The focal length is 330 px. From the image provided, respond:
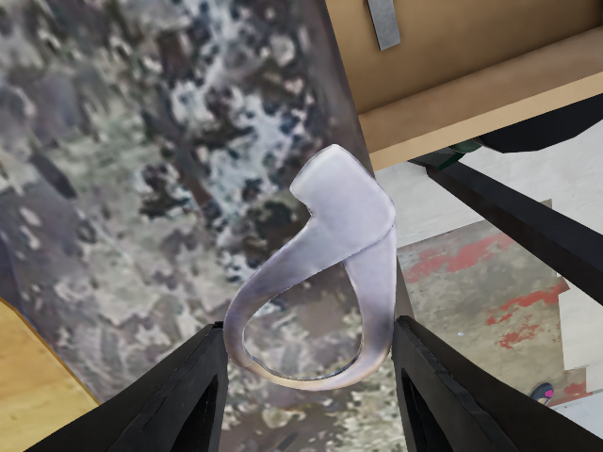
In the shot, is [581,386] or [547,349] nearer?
[547,349]

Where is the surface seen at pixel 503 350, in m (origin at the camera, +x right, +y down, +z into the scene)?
(0.814, 0.503, 1.337)

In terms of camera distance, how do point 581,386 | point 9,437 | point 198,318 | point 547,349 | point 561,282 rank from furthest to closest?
point 581,386
point 547,349
point 561,282
point 9,437
point 198,318

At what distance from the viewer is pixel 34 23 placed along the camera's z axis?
3.64 inches

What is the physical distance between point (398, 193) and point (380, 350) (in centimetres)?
101.2

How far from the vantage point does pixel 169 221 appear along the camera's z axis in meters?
0.117

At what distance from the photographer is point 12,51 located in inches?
3.75

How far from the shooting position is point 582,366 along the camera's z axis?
4.523 ft

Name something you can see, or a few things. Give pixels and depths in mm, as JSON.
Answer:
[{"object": "grey flat file", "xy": [385, 21], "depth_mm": 232}]

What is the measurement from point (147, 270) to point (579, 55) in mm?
244

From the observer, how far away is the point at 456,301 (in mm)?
1234

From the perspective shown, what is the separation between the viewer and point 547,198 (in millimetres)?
1072

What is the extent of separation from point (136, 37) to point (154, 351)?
11.8 cm

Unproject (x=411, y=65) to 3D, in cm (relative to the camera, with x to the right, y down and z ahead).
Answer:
(8.2, -11.9, 24.7)

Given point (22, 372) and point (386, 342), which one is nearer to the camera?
point (386, 342)

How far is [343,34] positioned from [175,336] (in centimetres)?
22.4

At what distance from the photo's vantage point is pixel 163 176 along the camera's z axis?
11.1 centimetres

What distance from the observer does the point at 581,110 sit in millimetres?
415
